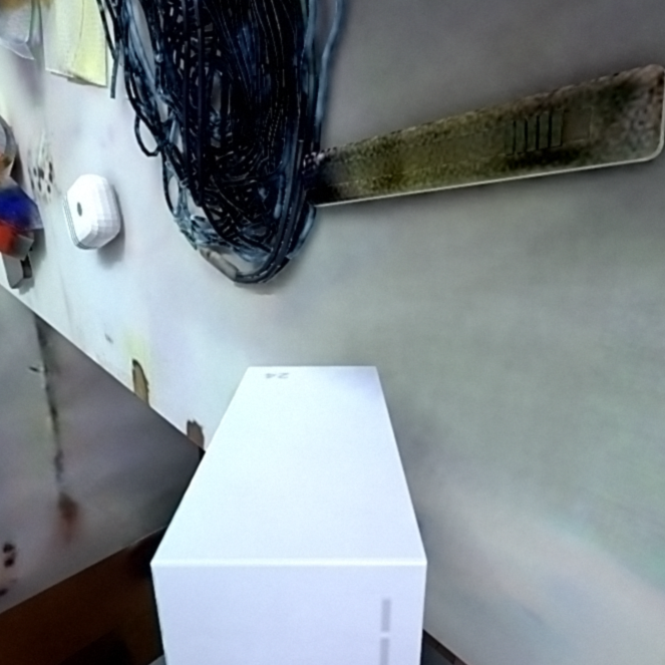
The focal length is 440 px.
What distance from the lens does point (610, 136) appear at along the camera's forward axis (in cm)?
10.5

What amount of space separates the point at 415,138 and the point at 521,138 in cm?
3.4

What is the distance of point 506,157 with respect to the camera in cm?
12.2

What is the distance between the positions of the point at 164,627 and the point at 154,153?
0.242 metres

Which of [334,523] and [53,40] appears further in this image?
[53,40]

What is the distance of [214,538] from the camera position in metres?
0.076

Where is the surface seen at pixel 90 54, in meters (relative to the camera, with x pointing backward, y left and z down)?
(-0.298, 0.164, -0.188)

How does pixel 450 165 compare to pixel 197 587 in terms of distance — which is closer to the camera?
pixel 197 587

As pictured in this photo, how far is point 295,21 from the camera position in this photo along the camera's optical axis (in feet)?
0.547

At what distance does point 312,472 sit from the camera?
94mm

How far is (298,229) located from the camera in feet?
0.626

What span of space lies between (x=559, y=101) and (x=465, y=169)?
1.11 inches

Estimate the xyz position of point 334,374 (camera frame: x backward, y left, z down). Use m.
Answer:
(-0.147, -0.001, 0.014)

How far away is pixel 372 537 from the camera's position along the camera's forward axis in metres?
0.076

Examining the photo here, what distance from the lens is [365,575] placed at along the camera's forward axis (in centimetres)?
7.2

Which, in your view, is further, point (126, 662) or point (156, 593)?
point (126, 662)

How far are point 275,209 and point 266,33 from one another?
6.8cm
